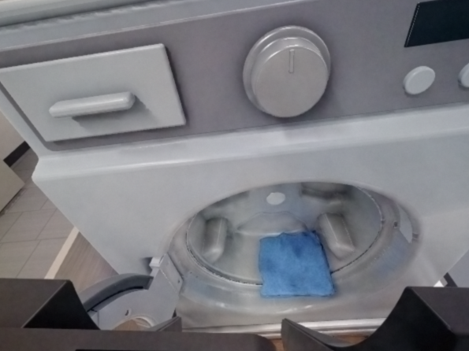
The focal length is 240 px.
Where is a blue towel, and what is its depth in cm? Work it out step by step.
Position in the image: (289, 256)
Edges: (258, 267), (328, 262)
Apparent size = √((328 − 258)² + (267 − 262)²) = 70 px
True size ≈ 10.1 cm
Distance from the camera = focal length × true size / apparent size = 240 × 10.1 / 70 = 34.6 cm
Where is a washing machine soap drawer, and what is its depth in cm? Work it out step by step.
Position in the image: (146, 89)
Edges: (20, 107), (174, 83)
Apparent size = √((174 − 20)² + (107 − 83)²) = 156 px
True size ≈ 10.0 cm
Distance from the camera = focal length × true size / apparent size = 240 × 10.0 / 156 = 15.4 cm
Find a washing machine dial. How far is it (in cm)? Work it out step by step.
Position in the image: (289, 85)
Edges: (246, 57), (327, 84)
Apparent size = √((327 − 246)² + (84 − 57)²) = 85 px
True size ≈ 4.5 cm
Distance from the camera = focal length × true size / apparent size = 240 × 4.5 / 85 = 12.7 cm
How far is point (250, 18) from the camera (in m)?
0.125
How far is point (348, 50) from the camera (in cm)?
13.6
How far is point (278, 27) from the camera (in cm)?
12.8
